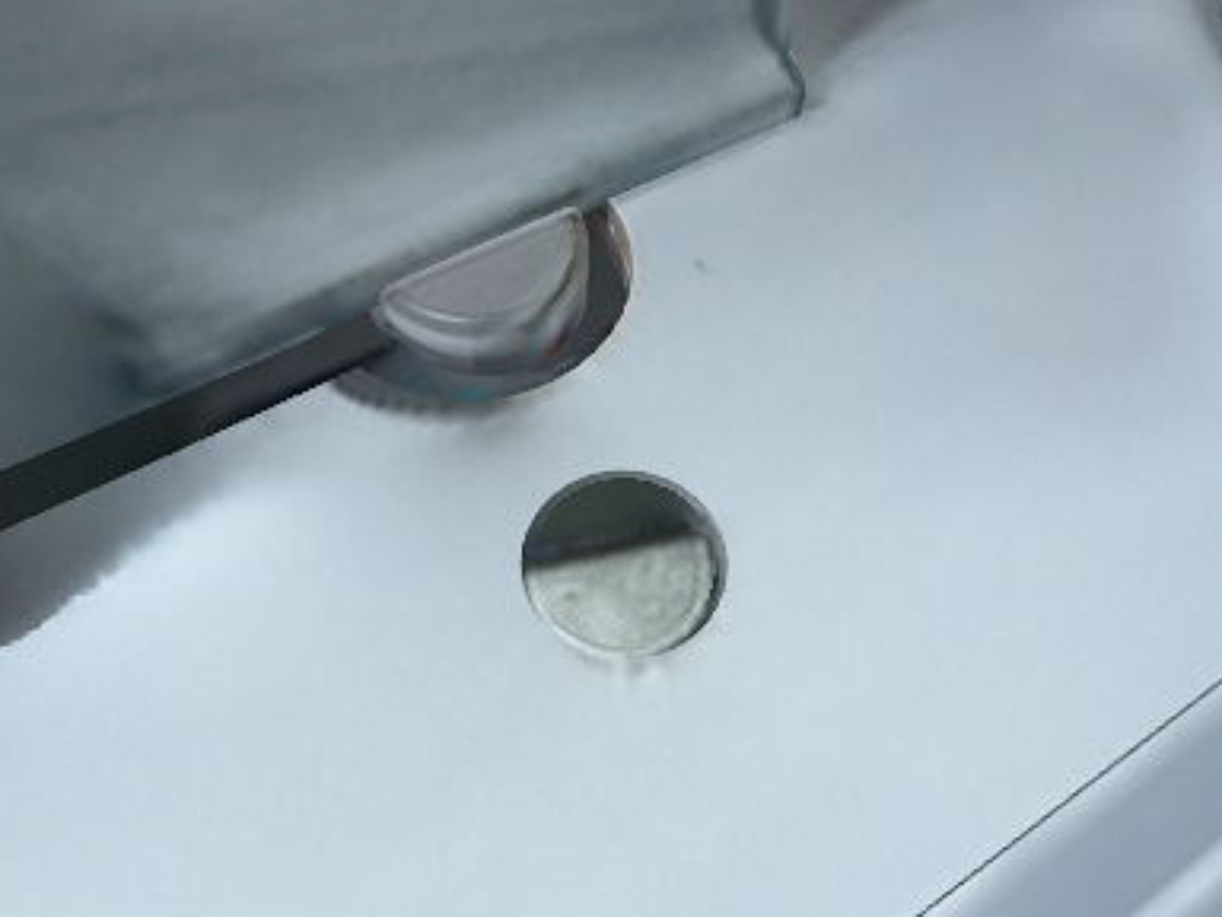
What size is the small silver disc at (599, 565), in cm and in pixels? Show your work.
Actual span: about 2.6 cm
Edges: (521, 565), (728, 565)
Span in pixels = 728 - 521 = 207 px
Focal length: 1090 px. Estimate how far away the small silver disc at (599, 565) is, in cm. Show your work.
Distance from the camera = focal length * actual span / span in pixels = 1090 * 2.6 / 207 = 13.7 cm
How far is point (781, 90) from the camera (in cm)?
17.3
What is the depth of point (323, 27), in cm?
11.5
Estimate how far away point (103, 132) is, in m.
0.11
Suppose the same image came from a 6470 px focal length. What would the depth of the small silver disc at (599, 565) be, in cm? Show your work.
Distance from the camera = focal length * actual span / span in pixels = 6470 * 2.6 / 207 = 81.3 cm
